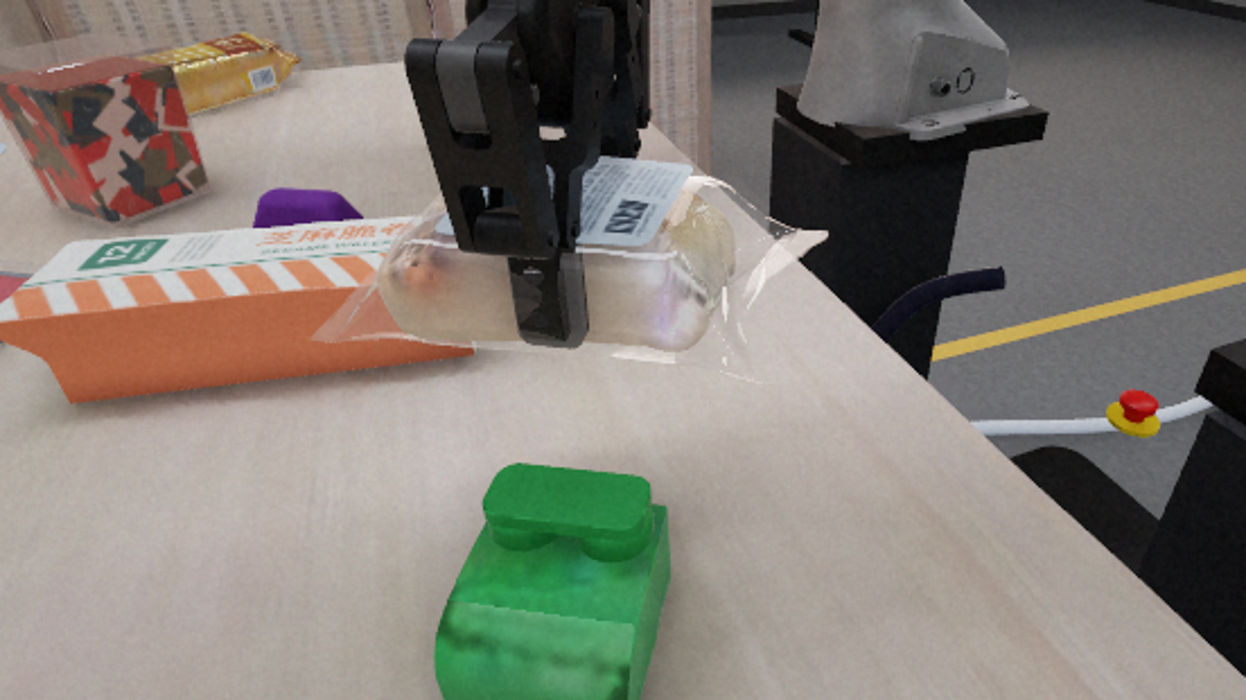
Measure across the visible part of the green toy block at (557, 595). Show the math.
Actual size: about 7.0 cm
Edges: (456, 579), (660, 613)
Size in the image = sqrt((660 - 456)^2 + (613 - 579)^2) = 207 px
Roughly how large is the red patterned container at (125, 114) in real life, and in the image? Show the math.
Actual size: about 14.1 cm
Edges: (65, 38), (119, 225)
Size in the image = sqrt((119 - 65)^2 + (225 - 38)^2) = 195 px
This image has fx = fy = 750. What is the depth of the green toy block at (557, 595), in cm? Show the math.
Depth = focal length * actual size / size in the image = 750 * 7.0 / 207 = 25.4 cm
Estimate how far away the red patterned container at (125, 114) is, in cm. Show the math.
Depth = focal length * actual size / size in the image = 750 * 14.1 / 195 = 54.2 cm
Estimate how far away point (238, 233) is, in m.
0.416
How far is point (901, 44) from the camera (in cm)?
63.2
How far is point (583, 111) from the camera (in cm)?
20.9
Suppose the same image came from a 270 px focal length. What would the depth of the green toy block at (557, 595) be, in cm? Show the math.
Depth = focal length * actual size / size in the image = 270 * 7.0 / 207 = 9.1 cm
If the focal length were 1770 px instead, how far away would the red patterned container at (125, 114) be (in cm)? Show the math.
Depth = focal length * actual size / size in the image = 1770 * 14.1 / 195 = 128.0 cm
